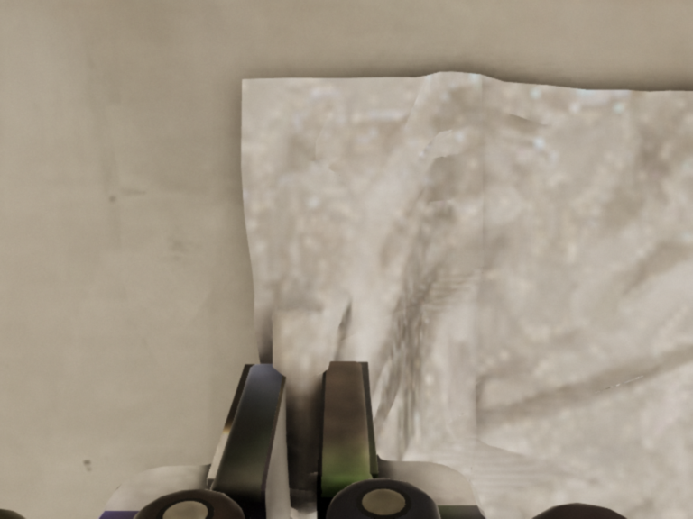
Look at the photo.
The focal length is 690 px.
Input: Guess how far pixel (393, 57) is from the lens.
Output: 5.7 inches.
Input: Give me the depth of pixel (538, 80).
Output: 5.8 inches.
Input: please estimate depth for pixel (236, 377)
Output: 6.7 inches.
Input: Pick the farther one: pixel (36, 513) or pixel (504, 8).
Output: Pixel (36, 513).
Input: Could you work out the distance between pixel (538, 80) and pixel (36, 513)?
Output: 6.5 inches.
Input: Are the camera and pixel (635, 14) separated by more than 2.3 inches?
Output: Yes.
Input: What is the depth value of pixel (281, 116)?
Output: 4.6 inches.
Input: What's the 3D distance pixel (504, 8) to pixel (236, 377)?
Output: 4.1 inches.
